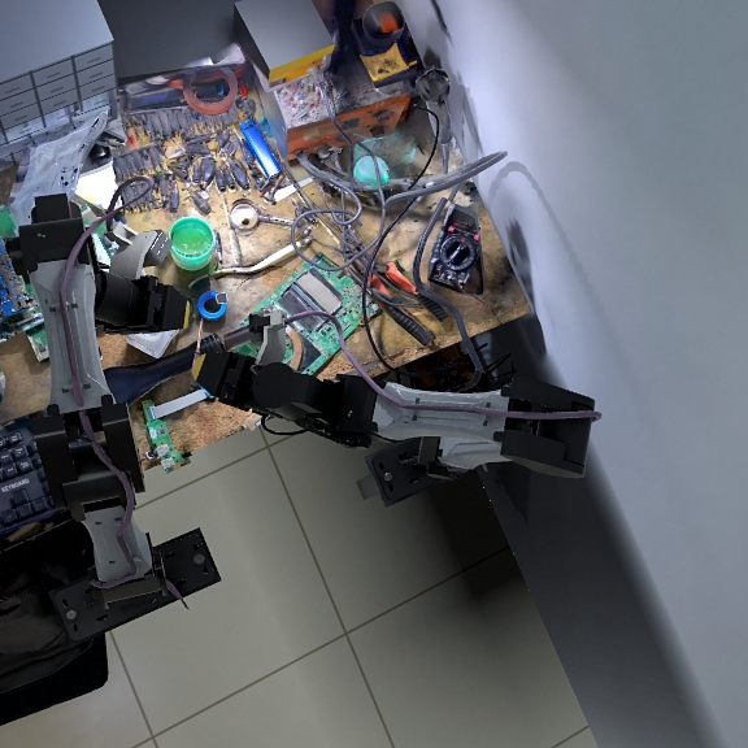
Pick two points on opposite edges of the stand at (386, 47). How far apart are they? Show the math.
True span ≈ 10.9 cm
Edges: (369, 6), (400, 81)
Span in the image = sqrt((400 - 369)^2 + (81 - 6)^2) = 81 px
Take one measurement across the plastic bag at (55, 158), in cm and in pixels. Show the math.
True span ≈ 8.5 cm
Edges: (42, 136), (75, 193)
Span in the image = sqrt((75 - 42)^2 + (193 - 136)^2) = 66 px
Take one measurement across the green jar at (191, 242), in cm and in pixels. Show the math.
True span ≈ 7.6 cm
Edges: (191, 217), (191, 269)
Span in the image = 269 - 217 = 52 px
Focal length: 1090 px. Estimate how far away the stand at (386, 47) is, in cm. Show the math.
Depth = focal length * true span / span in the image = 1090 * 10.9 / 81 = 146.7 cm
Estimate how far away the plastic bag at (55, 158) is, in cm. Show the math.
Depth = focal length * true span / span in the image = 1090 * 8.5 / 66 = 140.4 cm
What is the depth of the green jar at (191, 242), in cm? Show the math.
Depth = focal length * true span / span in the image = 1090 * 7.6 / 52 = 159.3 cm
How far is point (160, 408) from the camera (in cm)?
151.2
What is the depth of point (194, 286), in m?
1.557
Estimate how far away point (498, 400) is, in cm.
122.7
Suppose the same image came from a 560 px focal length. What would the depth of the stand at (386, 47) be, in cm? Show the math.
Depth = focal length * true span / span in the image = 560 * 10.9 / 81 = 75.4 cm
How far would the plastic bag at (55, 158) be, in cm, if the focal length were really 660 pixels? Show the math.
Depth = focal length * true span / span in the image = 660 * 8.5 / 66 = 85.0 cm
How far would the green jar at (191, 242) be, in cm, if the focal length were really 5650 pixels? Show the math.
Depth = focal length * true span / span in the image = 5650 * 7.6 / 52 = 825.8 cm
